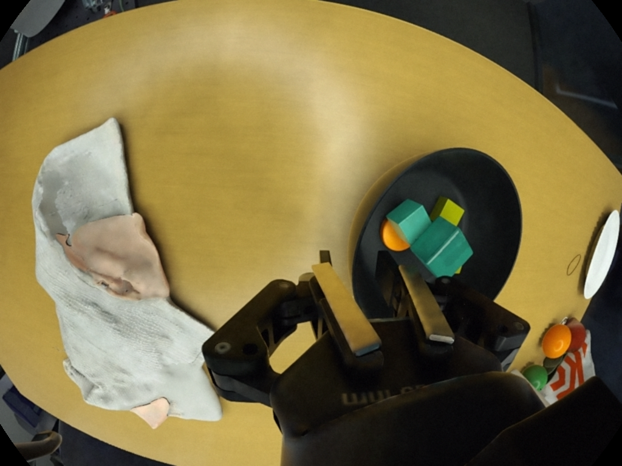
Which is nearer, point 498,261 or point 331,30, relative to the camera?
point 331,30

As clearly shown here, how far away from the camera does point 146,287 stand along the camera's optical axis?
0.647 ft

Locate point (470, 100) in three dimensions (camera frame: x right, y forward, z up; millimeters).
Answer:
(166, 199, 138)

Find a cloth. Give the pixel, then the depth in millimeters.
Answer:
(107, 246), 180 millimeters

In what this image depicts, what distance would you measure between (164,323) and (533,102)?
1.687ft

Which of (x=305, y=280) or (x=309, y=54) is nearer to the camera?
(x=305, y=280)

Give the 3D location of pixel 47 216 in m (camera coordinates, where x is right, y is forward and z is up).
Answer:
(-0.238, 0.137, 0.015)

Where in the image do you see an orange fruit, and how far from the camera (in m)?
[553, 342], 0.318 m

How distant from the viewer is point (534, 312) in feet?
1.061

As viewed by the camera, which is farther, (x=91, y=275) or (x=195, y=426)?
(x=195, y=426)

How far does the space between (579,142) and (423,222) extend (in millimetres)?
388

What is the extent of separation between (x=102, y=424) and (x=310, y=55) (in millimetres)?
815

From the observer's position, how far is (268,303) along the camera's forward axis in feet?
0.340

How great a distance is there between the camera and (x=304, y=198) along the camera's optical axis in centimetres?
21.7

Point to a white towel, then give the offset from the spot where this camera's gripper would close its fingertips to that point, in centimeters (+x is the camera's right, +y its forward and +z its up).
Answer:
(71, 192), offset (-26.9, -0.3, 6.1)

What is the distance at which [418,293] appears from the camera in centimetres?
9.4

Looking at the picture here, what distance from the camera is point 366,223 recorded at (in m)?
0.154

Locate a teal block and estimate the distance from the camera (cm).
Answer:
(409, 213), 19.1 cm

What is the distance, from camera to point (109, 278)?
174 millimetres

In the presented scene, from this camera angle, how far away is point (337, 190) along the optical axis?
0.218m

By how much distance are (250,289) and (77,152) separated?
231mm

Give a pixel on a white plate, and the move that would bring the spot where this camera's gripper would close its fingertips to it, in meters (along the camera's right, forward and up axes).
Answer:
(592, 278), offset (0.690, 0.169, -0.094)
